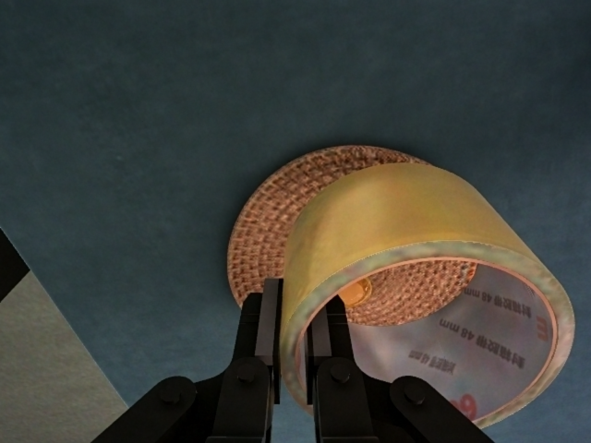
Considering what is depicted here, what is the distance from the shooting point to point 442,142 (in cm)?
21.0

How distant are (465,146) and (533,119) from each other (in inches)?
1.37

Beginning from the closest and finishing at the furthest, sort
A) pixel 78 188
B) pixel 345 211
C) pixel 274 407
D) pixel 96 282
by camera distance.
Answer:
pixel 345 211, pixel 78 188, pixel 96 282, pixel 274 407

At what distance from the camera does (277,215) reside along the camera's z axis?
0.737 ft

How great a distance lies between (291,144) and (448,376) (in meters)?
0.133

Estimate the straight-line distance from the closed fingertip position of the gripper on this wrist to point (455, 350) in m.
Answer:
0.073

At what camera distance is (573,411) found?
331 mm

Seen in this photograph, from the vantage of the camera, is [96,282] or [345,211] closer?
[345,211]

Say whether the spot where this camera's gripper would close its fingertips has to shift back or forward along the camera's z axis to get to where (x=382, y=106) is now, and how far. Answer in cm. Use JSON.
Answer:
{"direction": "forward", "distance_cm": 5.9}

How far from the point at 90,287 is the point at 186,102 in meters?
0.148

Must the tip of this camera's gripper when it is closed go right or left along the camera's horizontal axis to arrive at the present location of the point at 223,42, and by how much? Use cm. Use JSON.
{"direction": "left", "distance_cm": 3.4}

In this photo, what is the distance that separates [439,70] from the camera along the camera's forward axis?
191 millimetres

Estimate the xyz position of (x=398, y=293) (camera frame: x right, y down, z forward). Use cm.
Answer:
(6.7, 4.7, 25.4)

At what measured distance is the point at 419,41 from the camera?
184mm

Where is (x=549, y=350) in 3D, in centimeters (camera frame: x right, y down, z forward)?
(7.8, 3.9, 11.9)

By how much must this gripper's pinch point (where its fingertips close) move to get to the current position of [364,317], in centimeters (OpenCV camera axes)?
(4.7, 3.4, 12.5)

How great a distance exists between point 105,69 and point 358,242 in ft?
0.523

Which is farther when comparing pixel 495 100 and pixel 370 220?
pixel 495 100

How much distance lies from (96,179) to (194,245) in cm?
6.7

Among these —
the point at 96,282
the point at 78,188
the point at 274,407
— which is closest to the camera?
the point at 78,188

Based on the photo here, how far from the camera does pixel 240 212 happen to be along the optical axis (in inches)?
8.95

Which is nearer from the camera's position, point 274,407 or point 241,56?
point 241,56

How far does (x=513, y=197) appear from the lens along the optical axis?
22.6 cm

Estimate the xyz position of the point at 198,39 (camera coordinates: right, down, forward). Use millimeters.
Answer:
(-46, -86, 184)

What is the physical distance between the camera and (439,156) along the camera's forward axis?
0.214 m

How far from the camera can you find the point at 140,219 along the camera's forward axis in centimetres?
23.5

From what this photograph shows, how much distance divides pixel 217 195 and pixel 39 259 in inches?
5.06
